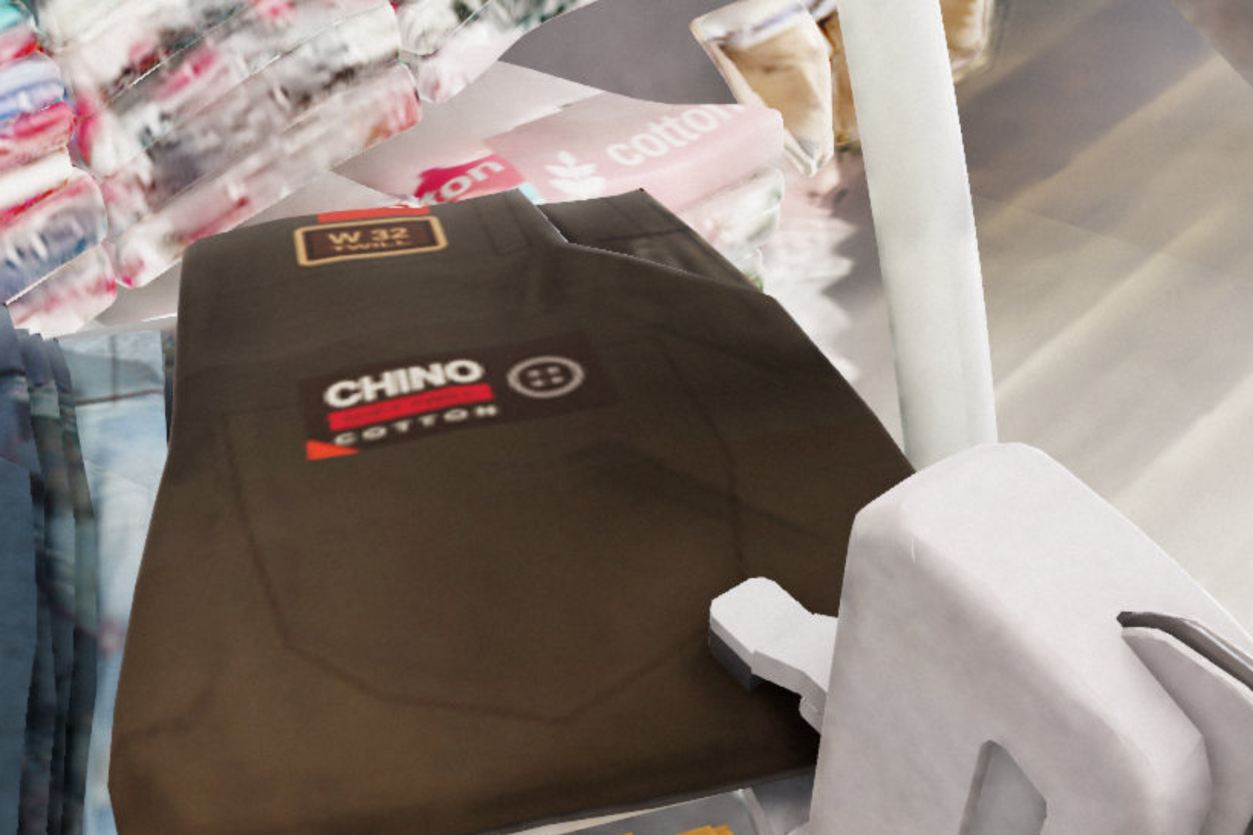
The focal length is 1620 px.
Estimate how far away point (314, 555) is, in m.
0.40
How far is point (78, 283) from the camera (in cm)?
98.7
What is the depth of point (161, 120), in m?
0.98
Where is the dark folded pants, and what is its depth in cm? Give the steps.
Position in the image: (545, 514)
Endpoints: (137, 576), (891, 436)
Span in pixels = √((891 − 137)² + (576 − 436)²) = 767 px
Actual span ≈ 19.5 cm
Distance = focal length × actual span ÷ span in pixels = 1620 × 19.5 ÷ 767 = 41.2 cm
